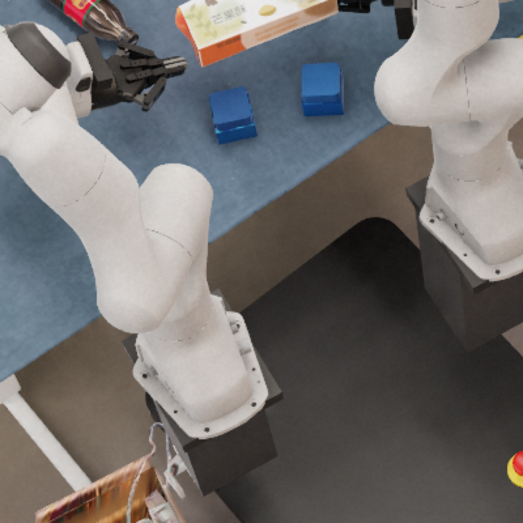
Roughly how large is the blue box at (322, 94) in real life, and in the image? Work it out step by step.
Physical span: about 8.6 cm
Edge pixels: (322, 62), (322, 116)
Span in pixels = 116 - 62 = 54 px
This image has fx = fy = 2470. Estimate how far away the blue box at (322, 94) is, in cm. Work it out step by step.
Depth = focal length * physical span / span in pixels = 2470 * 8.6 / 54 = 393.4 cm
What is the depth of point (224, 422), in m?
3.67
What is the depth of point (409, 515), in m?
4.19
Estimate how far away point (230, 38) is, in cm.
378.1
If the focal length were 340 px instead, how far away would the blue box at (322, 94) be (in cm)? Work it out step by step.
Depth = focal length * physical span / span in pixels = 340 * 8.6 / 54 = 54.1 cm
